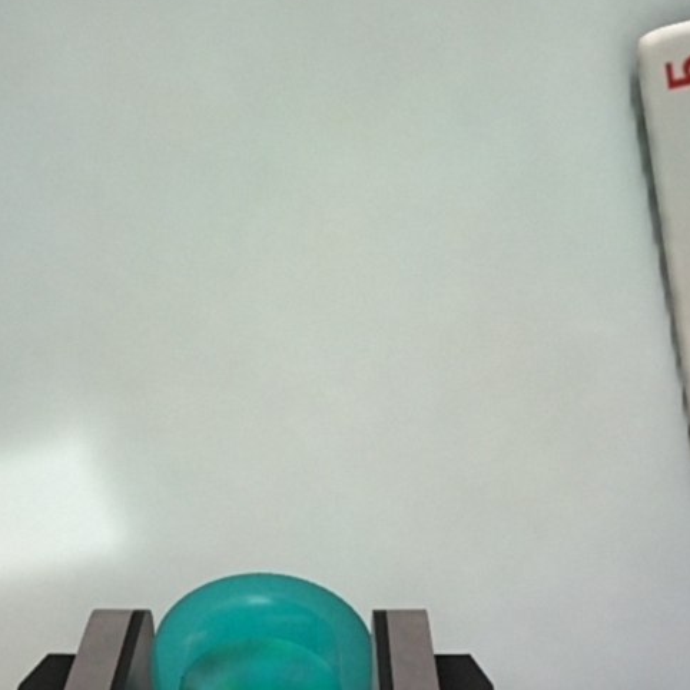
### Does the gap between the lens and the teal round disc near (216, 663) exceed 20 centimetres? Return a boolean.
False

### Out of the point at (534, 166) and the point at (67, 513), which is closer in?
The point at (534, 166).

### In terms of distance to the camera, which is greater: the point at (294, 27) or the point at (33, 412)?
The point at (33, 412).

